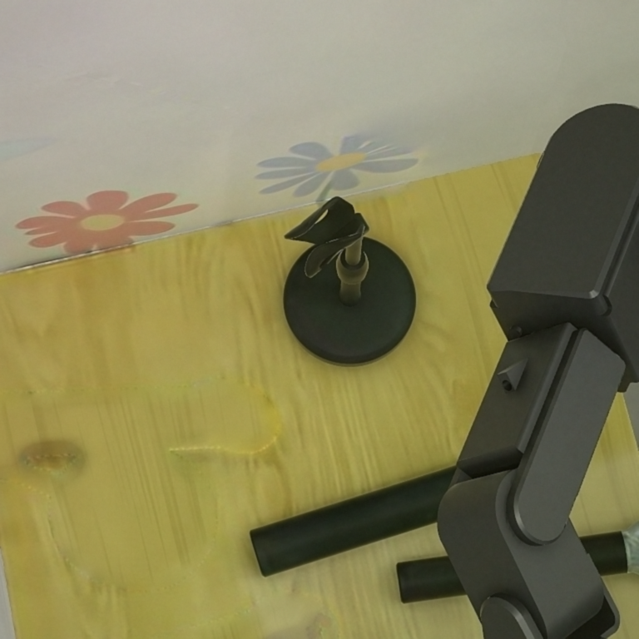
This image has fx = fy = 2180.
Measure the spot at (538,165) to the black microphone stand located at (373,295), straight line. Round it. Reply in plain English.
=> In the real scene, the spot at (538,165) and the black microphone stand located at (373,295) are separated by 0.3 metres, point to point.
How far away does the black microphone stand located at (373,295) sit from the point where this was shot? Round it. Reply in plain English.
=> In camera coordinates, the black microphone stand located at (373,295) has a depth of 1.8 metres.
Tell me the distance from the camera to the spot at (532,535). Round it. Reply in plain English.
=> The picture puts the spot at (532,535) at a depth of 1.3 metres.
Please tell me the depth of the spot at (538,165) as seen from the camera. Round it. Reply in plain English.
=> The distance between the camera and the spot at (538,165) comes out to 1.5 metres.
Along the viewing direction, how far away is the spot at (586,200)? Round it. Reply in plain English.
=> The spot at (586,200) sits 1.4 metres from the camera.
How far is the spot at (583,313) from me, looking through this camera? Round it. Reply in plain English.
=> As far as I can tell, the spot at (583,313) is 1.4 metres from the camera.
